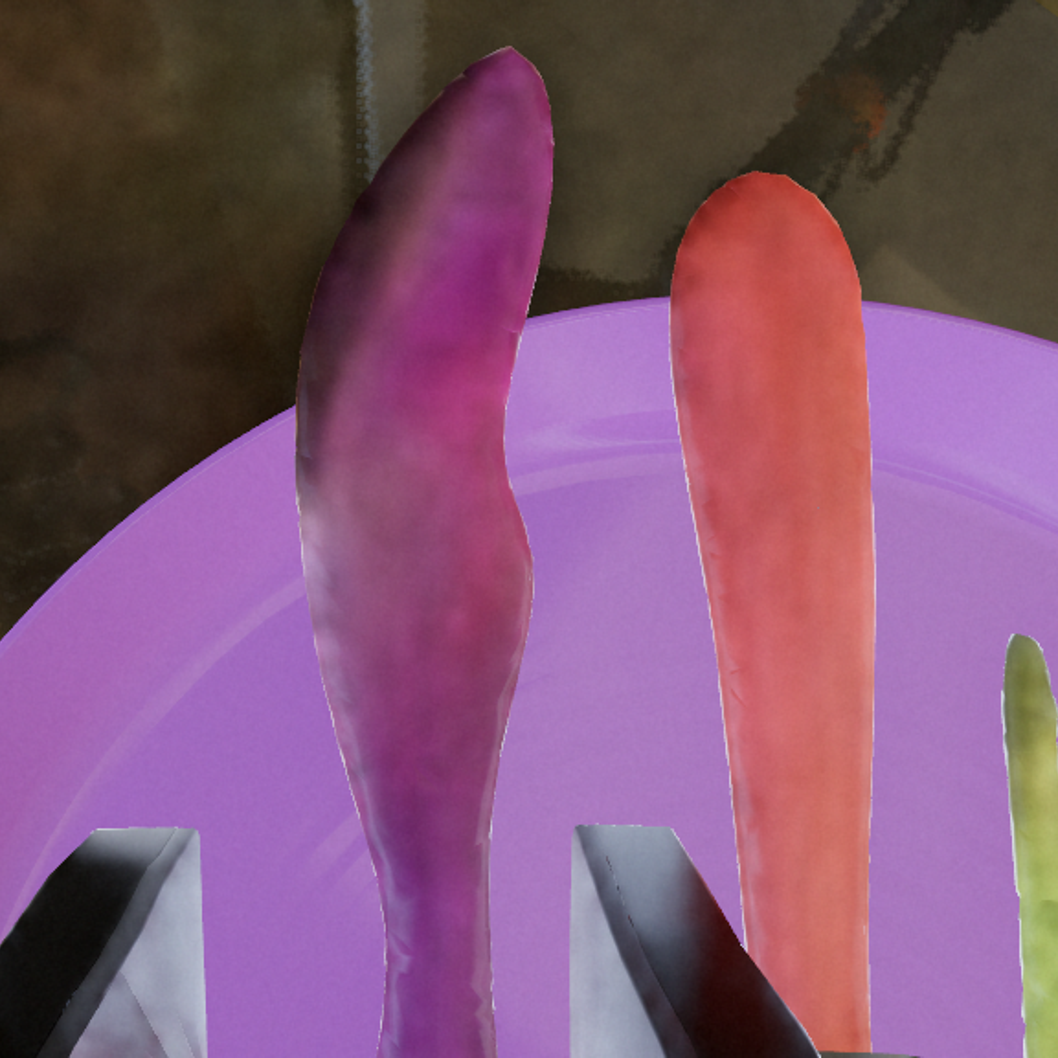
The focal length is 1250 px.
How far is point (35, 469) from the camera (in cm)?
14.3
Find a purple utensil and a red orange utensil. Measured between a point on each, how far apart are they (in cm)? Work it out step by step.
Purple utensil: pixel (406, 574), depth: about 11.6 cm
Red orange utensil: pixel (750, 465), depth: about 11.9 cm
Difference across the image: about 3.4 cm
Depth difference = 11.9 - 11.6 = 0.3 cm
Total distance = sqrt(difference across the image^2 + depth difference^2) = sqrt(3.4^2 + 0.3^2) = 3.4 cm
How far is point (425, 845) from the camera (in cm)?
11.6
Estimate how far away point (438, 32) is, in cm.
15.3
